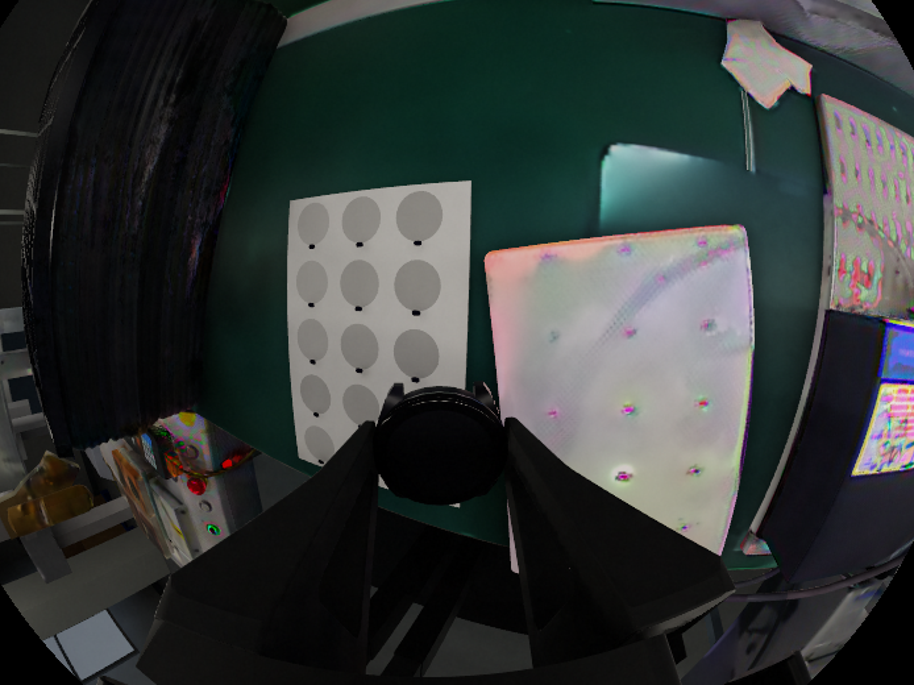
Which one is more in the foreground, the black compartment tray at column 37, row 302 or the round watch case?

round watch case

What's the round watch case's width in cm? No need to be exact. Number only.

4

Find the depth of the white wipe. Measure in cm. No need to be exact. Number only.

13

